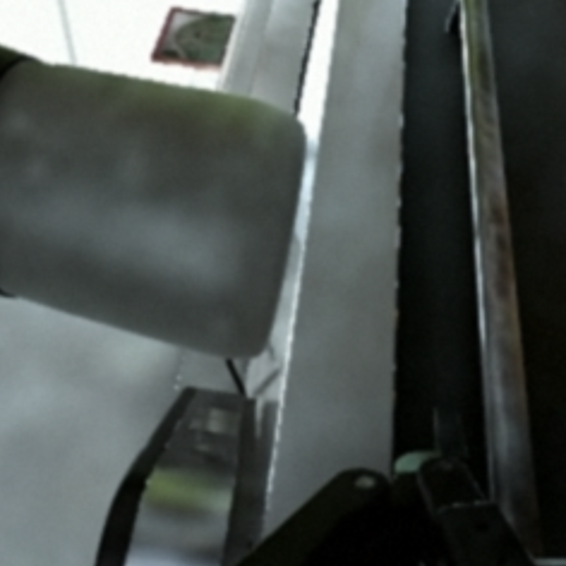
Query: Pixel x=68, y=159 closer than pixel x=468, y=519?
A. No
B. Yes
Result: A
Query: What is the distance between the camera and pixel x=358, y=344?
A. 9.1 centimetres
B. 36.2 centimetres
C. 18.1 centimetres
D. 4.6 centimetres
Result: C
Query: More than 32 centimetres between the camera and pixel x=63, y=521?
A. Yes
B. No
Result: A
Query: Work out how far pixel x=404, y=353 is from the camera's viewpoint.
A. 32.3 centimetres
B. 20.5 centimetres
C. 13.0 centimetres
Result: B
Query: How far is it from pixel x=63, y=521 over to pixel x=404, y=353?
A. 103.5 centimetres
B. 68.4 centimetres
C. 237.2 centimetres
D. 156.7 centimetres
Result: B
Query: How far from the camera would you say pixel x=185, y=22 is?
A. 88.9 centimetres
B. 134.7 centimetres
C. 204.0 centimetres
D. 309.0 centimetres
Result: B
Query: Pixel x=454, y=197 — depth?
A. 13.6 centimetres
B. 26.2 centimetres
Result: B
Query: Estimate, in the real 3D scene, the distance from pixel x=68, y=159 to pixel x=454, y=197.
A. 122.6 centimetres
B. 18.1 centimetres
C. 34.3 centimetres
D. 64.8 centimetres
Result: B
